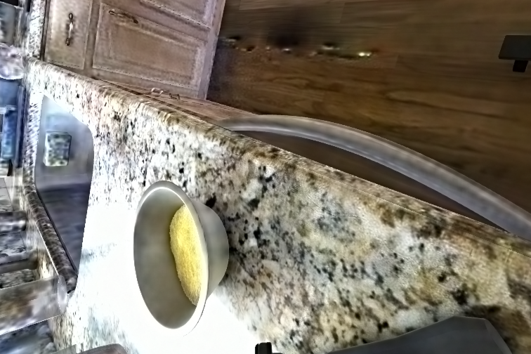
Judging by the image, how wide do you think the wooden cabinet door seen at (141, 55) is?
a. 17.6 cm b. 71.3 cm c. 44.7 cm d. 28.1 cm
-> d.
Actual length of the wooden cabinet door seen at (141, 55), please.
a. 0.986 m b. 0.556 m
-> b.
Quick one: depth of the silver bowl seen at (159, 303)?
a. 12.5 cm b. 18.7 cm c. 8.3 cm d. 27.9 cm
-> d.
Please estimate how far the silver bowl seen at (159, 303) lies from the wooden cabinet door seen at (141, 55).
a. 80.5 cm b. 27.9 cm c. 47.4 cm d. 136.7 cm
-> d.
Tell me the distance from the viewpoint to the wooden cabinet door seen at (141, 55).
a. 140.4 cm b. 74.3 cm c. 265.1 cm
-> a.
